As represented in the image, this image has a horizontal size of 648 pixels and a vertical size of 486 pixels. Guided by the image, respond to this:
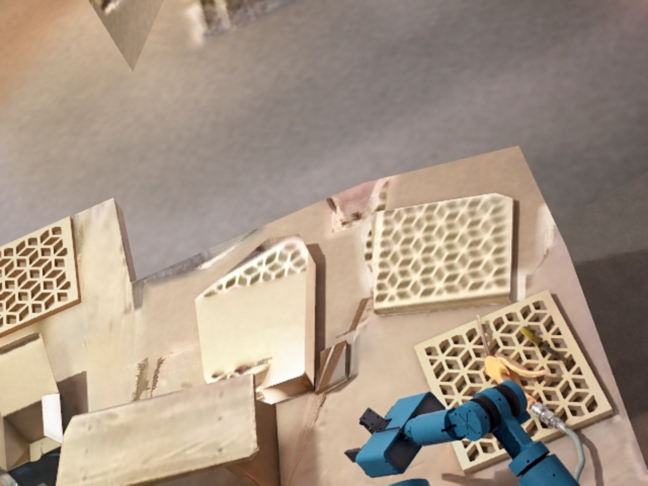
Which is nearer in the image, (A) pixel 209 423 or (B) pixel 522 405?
(B) pixel 522 405

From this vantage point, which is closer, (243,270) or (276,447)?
(276,447)

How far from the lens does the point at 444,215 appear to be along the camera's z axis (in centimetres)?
227.8

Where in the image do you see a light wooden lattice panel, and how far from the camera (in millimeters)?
(590, 394), 1895 millimeters

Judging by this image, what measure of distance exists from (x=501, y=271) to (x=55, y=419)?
93.3 cm

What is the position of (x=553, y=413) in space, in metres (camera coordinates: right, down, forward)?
(0.398, 0.296, 1.868)

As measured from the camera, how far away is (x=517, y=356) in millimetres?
2009

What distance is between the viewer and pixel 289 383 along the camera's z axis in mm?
2099

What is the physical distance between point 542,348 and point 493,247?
0.27 m

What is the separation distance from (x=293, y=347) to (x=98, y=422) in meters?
0.40

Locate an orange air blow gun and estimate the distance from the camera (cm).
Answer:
(495,370), 195.3 cm

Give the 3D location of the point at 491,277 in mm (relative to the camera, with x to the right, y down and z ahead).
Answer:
(332, 69, 2132)

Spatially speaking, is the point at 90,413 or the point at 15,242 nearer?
the point at 90,413

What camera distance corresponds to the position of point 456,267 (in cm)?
217.7

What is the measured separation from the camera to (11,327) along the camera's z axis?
2.52 m

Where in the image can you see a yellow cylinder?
(534, 337)

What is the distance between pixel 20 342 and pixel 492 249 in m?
0.99

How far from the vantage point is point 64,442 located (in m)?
2.00

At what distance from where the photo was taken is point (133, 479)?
1.90 meters

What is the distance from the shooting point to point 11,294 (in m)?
2.59
